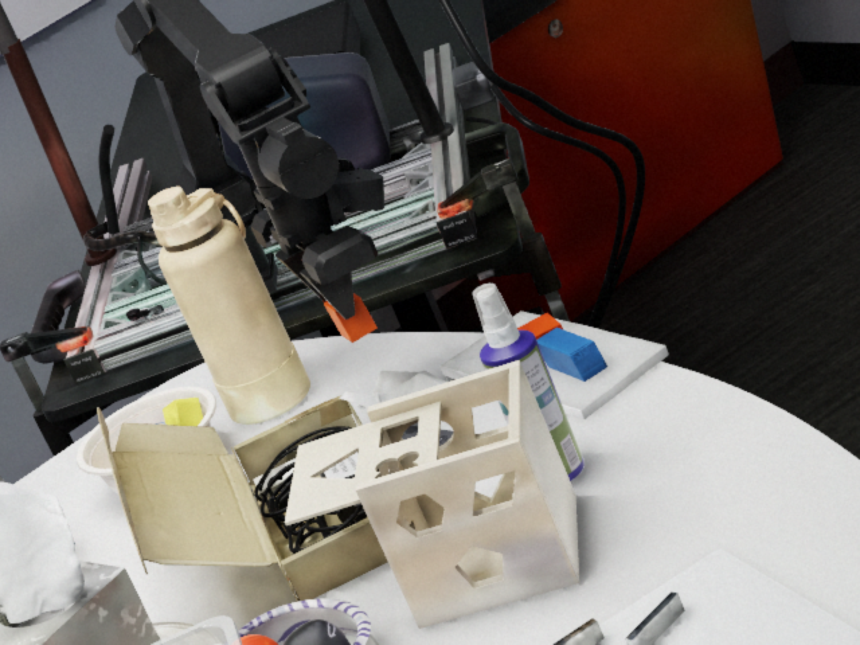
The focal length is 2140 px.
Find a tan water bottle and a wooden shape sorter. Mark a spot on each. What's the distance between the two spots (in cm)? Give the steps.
Tan water bottle: at (229, 335), depth ≈ 219.7 cm
Wooden shape sorter: at (464, 543), depth ≈ 174.0 cm
Gap across the image ≈ 27.3 cm
Depth gap = 219.7 - 174.0 = 45.7 cm
Straight-line distance = sqrt(gap across the image^2 + depth gap^2) = sqrt(27.3^2 + 45.7^2) = 53.2 cm
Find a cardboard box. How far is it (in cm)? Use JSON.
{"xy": [168, 484], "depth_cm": 201.5}
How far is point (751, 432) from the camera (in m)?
1.85
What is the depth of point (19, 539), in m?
1.77
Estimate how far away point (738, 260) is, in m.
3.92
